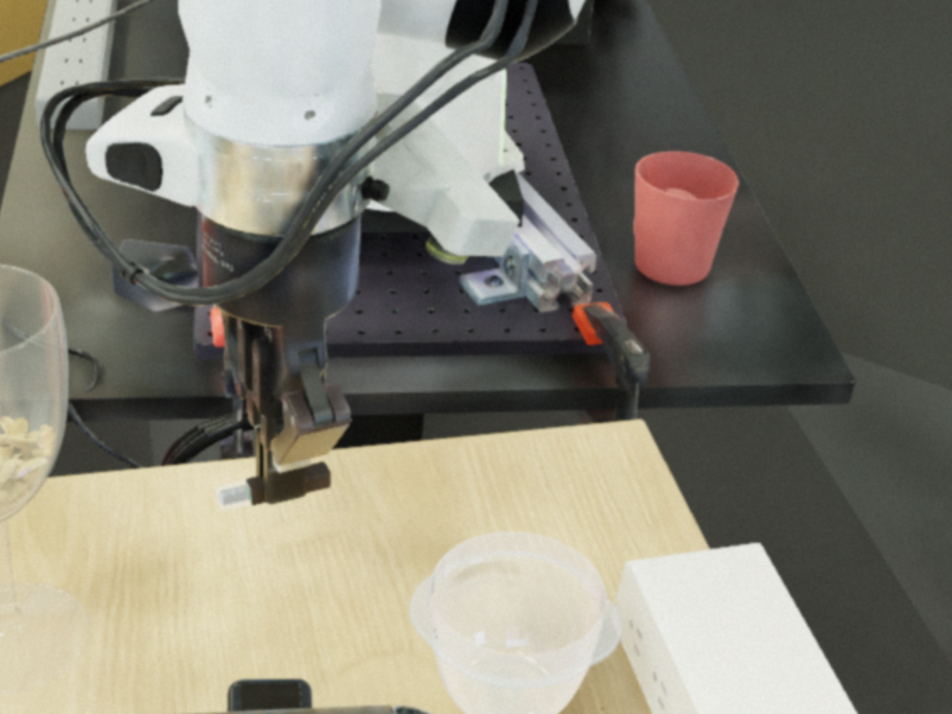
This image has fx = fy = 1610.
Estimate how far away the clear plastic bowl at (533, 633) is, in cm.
80.1
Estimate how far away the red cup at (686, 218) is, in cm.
124.7
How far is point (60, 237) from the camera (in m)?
1.202
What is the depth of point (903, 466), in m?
2.229
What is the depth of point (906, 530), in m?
2.115
